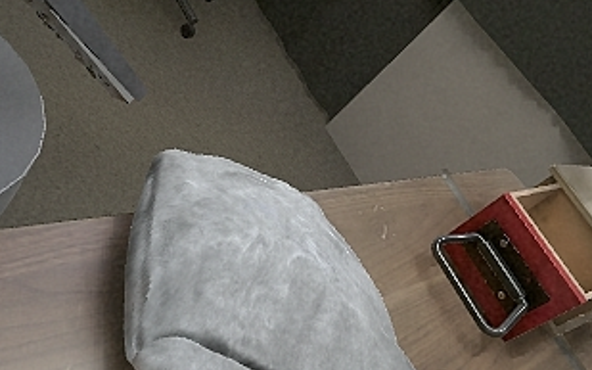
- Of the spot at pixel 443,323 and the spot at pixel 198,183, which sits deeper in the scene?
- The spot at pixel 443,323.
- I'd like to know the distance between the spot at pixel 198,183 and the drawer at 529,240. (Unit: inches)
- 13.3 inches.
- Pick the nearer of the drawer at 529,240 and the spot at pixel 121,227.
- The spot at pixel 121,227.
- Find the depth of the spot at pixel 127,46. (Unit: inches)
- 76.6 inches.
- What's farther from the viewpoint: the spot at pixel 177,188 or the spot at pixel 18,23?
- The spot at pixel 18,23.
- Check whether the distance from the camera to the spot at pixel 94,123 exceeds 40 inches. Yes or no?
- Yes.
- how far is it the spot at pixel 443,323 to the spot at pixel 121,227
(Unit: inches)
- 12.4 inches.
